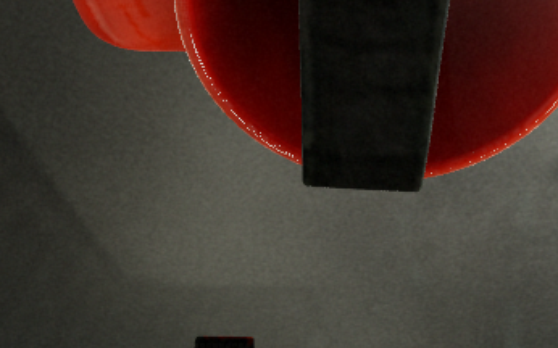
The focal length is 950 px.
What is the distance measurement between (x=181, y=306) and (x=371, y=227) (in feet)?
0.300

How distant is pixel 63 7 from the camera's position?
0.328 metres

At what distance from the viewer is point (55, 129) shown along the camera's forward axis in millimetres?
357

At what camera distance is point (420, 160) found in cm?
18.8

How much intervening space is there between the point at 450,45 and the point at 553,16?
0.039 meters

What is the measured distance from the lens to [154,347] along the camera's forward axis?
0.423m

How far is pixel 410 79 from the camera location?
0.582 feet

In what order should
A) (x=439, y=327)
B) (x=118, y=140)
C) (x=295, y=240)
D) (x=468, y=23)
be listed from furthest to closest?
(x=439, y=327), (x=295, y=240), (x=118, y=140), (x=468, y=23)

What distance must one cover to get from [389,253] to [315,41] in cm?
22.0

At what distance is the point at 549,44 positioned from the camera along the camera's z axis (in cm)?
21.6

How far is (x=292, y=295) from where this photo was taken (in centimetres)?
40.1

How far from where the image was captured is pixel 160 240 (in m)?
0.386

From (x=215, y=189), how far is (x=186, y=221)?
0.067 feet

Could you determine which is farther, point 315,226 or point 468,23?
point 315,226

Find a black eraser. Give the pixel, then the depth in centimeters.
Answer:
(358, 58), 17.6 centimeters

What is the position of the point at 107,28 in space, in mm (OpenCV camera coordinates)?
(-40, -34, 231)

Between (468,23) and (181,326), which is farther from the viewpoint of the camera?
(181,326)

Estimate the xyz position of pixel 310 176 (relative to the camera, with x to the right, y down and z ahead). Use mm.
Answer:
(6, 1, 195)
